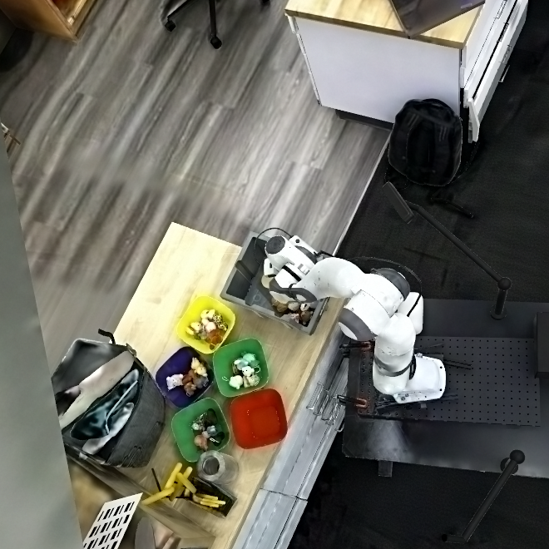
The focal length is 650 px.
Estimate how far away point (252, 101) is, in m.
3.88
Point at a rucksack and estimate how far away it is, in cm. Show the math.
Position in the image: (433, 131)
Endpoints: (388, 150), (472, 160)
Span in the image = sqrt((472 - 388)^2 + (160 - 150)^2) = 85 px
Physical span ≈ 41.6 cm
Distance from the camera = focal length * physical span / span in the image = 650 * 41.6 / 85 = 318.1 cm
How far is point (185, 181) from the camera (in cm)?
384.1
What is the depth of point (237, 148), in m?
3.81
